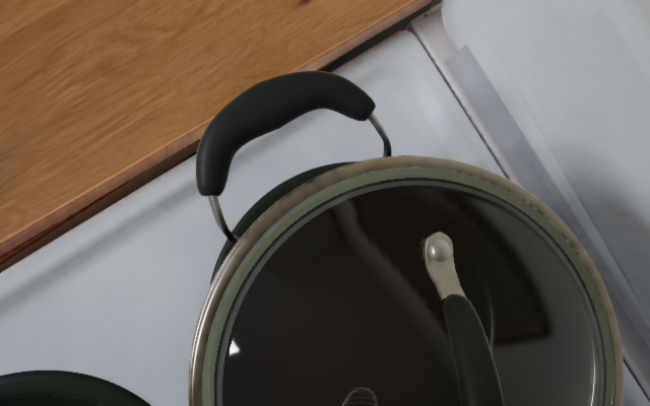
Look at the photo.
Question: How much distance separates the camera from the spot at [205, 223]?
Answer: Roughly 28.2 centimeters

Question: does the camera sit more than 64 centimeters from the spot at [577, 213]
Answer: No

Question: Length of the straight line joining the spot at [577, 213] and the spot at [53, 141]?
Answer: Roughly 32.3 centimeters

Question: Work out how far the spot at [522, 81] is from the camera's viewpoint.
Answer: Roughly 27.2 centimeters

